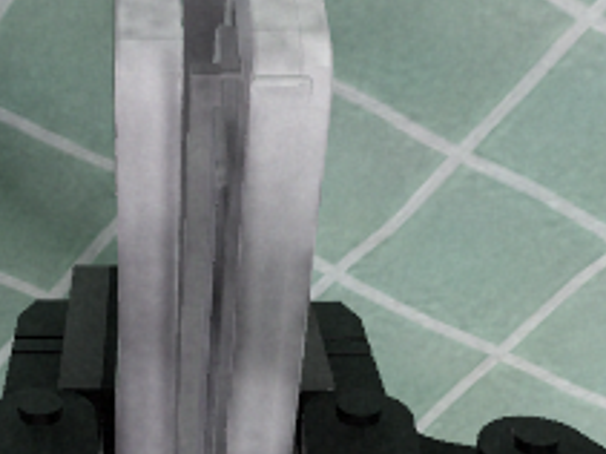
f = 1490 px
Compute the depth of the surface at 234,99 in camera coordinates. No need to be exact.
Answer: 15 centimeters
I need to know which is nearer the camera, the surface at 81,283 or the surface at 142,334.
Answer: The surface at 142,334
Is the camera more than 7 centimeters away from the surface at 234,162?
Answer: Yes
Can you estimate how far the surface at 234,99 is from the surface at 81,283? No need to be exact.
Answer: 6 centimeters
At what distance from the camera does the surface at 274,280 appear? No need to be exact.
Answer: 14 centimeters
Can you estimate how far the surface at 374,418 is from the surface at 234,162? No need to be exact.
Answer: 3 centimeters
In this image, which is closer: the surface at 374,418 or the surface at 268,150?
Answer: The surface at 268,150
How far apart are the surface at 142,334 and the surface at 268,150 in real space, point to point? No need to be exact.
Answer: 3 centimeters
